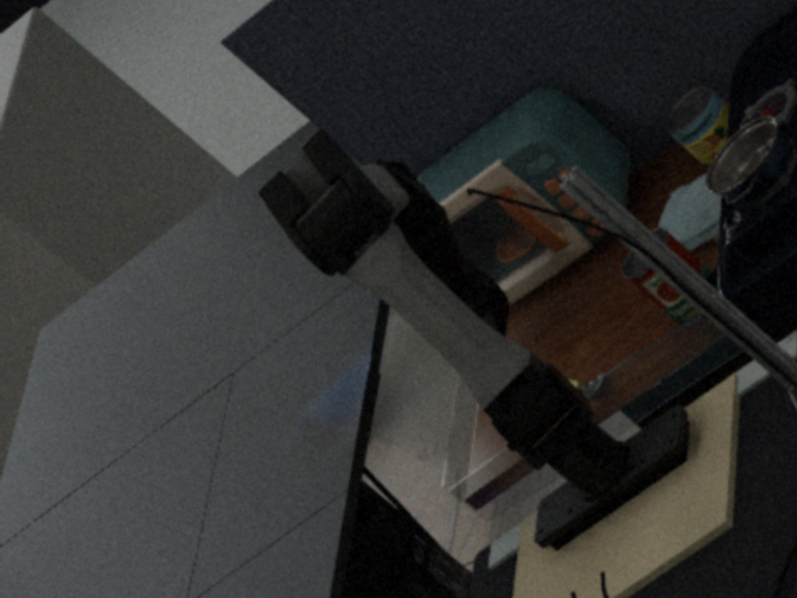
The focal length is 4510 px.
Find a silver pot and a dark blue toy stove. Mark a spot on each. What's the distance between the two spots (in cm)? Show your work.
Silver pot: at (755, 174), depth ≈ 460.5 cm
Dark blue toy stove: at (794, 63), depth ≈ 477.6 cm
Offset across the image ≈ 13.6 cm
Depth offset = 477.6 - 460.5 = 17.1 cm
Total distance = √(offset across the image² + depth offset²) = √(13.6² + 17.1²) = 21.8 cm
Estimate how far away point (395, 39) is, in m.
4.932
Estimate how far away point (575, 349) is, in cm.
483.9
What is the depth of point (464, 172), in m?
4.949
